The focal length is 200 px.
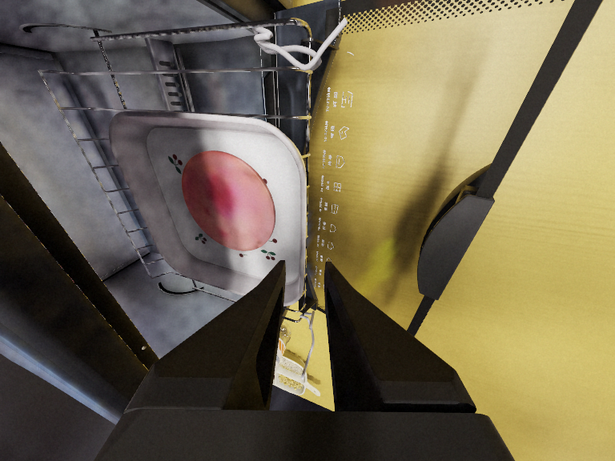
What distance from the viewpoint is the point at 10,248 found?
0.043 meters

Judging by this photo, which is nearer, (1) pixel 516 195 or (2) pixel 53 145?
(1) pixel 516 195

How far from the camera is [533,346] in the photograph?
0.721 feet

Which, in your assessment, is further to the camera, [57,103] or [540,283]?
[540,283]

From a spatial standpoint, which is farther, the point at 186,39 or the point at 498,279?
the point at 498,279

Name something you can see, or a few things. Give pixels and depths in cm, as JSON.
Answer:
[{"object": "white divided plate", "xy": [288, 374], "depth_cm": 43.7}, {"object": "white square dish", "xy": [160, 161], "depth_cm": 15.7}, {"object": "pink oval disc", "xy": [224, 182], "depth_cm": 14.3}]

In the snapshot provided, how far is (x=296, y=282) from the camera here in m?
0.172

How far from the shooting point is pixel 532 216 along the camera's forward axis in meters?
0.162

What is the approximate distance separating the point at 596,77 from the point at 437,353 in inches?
12.01

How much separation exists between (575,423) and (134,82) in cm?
63.9

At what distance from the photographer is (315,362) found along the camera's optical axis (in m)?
0.403

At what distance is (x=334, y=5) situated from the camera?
0.107m

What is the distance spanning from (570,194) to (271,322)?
231mm

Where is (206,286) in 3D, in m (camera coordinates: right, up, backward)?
(-0.135, -0.074, -0.263)

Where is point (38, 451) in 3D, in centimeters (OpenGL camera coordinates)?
(-43.8, -36.1, -32.2)

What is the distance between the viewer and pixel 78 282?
2.40 inches

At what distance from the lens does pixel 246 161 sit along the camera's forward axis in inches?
5.23

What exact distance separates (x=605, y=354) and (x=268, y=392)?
0.339 meters
